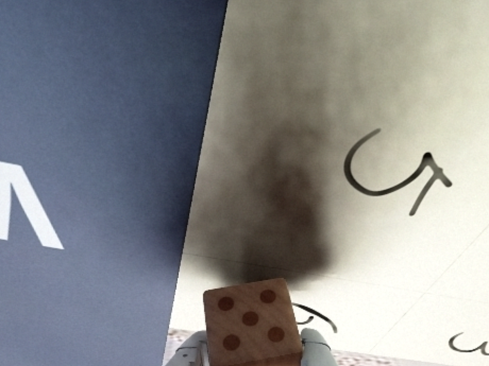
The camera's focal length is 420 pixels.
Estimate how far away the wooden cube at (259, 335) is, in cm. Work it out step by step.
True span ≈ 2.9 cm
Edges: (208, 345), (298, 329)
Span in pixels = √((298 − 208)² + (345 − 329)²) = 91 px
Distance = focal length × true span / span in pixels = 420 × 2.9 / 91 = 13.4 cm
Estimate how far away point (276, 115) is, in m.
0.12
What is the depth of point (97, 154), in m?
0.13
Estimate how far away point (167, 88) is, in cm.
11.2
